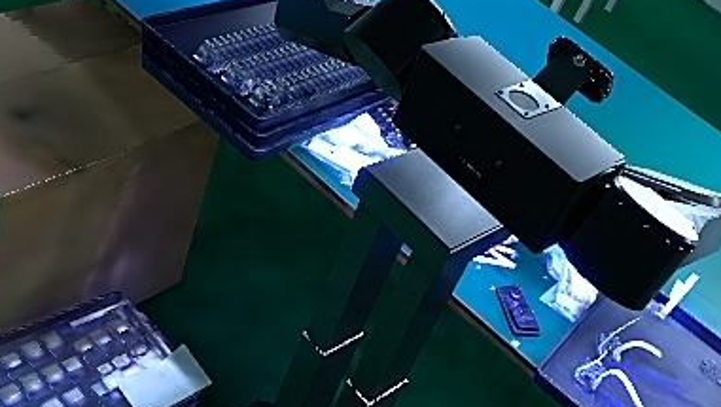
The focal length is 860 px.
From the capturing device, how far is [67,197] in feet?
5.89

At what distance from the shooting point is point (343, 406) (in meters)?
1.19

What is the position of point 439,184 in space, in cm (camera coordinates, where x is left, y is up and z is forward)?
(-9.6, 2.3, 103.1)

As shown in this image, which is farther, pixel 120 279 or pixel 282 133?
pixel 120 279

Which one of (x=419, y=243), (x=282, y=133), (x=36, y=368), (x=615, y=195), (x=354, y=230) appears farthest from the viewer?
(x=36, y=368)

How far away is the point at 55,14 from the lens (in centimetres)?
209.3

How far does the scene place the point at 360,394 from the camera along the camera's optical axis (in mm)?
1157

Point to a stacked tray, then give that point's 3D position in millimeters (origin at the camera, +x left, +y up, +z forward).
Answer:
[209, 21], at (293, 359, 1754)

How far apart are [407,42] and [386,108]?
2.436ft

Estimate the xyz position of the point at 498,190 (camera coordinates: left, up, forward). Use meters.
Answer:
(-0.162, 0.016, 0.998)

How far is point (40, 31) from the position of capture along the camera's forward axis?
2.02 m

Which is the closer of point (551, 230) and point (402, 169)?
point (551, 230)

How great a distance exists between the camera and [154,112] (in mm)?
1936

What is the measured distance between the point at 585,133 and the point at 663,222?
0.525ft

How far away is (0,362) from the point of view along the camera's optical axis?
74.62 inches

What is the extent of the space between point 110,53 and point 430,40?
1.12m

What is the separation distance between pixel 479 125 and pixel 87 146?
1053mm

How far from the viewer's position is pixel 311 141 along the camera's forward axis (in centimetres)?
165.8
